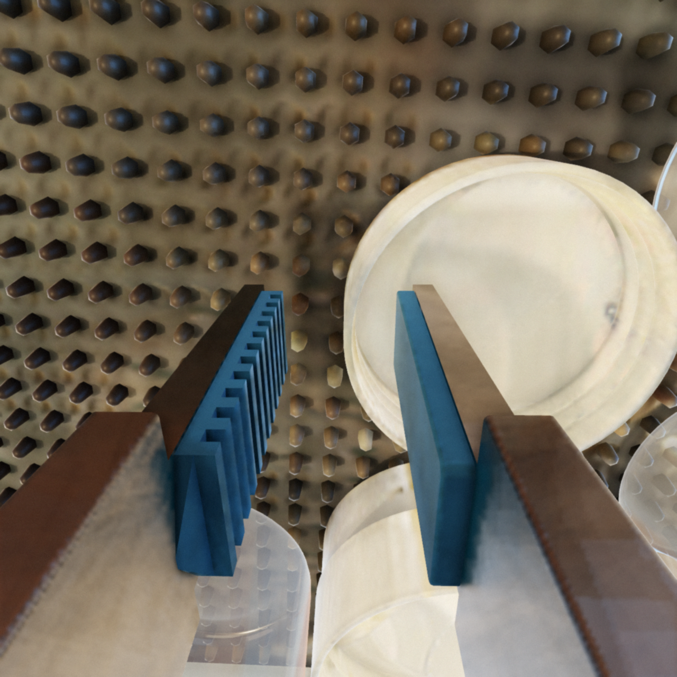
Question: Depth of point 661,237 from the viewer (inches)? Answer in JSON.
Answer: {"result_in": 3.1}

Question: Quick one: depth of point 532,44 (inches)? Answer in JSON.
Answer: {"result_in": 3.5}

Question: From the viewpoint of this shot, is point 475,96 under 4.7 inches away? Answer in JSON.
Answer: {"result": true}

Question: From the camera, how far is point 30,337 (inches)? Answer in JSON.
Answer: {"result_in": 4.6}

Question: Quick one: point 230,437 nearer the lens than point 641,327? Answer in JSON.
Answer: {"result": true}

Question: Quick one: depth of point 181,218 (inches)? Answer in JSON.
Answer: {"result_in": 4.0}

